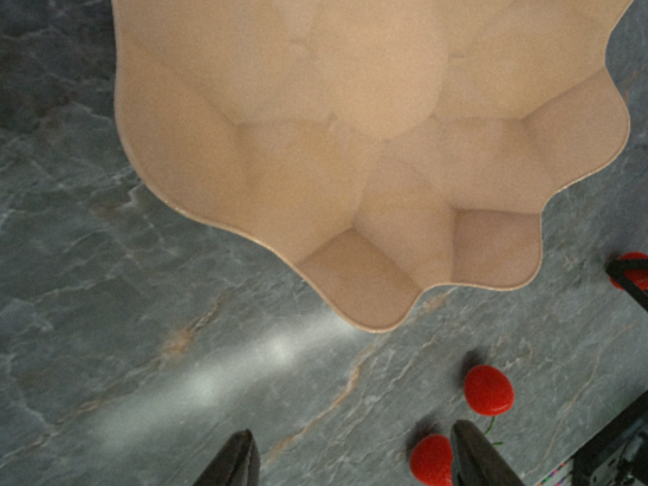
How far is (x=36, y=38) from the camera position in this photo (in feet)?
0.466

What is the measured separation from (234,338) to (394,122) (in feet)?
0.486

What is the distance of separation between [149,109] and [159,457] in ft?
0.597

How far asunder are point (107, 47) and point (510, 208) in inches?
8.08

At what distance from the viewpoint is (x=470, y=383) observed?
266mm

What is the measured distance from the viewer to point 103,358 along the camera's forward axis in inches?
6.91

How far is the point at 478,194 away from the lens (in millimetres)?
200

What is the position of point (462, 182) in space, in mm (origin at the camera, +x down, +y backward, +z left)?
(-36, -202, -83)

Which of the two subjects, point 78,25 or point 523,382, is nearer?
point 78,25

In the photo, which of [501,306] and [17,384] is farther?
[501,306]

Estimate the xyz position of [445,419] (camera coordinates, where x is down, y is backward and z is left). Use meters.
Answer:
(0.150, -0.286, -0.104)

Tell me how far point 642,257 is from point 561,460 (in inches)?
10.44

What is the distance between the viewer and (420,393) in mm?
266

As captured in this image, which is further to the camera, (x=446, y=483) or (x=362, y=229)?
(x=446, y=483)

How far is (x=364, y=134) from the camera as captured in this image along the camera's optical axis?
190 mm

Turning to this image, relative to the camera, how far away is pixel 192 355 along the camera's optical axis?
191mm

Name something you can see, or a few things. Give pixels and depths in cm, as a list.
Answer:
- red small fruit [486,394]: 25.5 cm

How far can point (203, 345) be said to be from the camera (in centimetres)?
19.2
